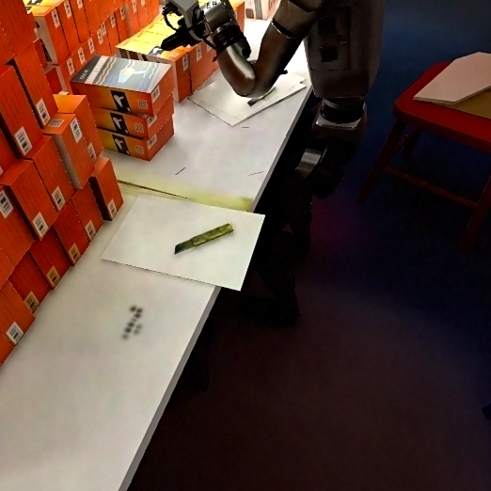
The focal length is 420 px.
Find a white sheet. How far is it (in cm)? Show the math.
Position in the image: (176, 224)
Edges: (122, 223), (252, 253)
Size in pixels = sqrt((252 - 122)^2 + (253 - 223)^2) = 133 px
Actual size: about 25.5 cm
Depth = focal length * actual size / size in pixels = 420 * 25.5 / 133 = 80.5 cm
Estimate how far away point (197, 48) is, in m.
1.038
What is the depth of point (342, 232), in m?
1.706
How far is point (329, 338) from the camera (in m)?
1.404
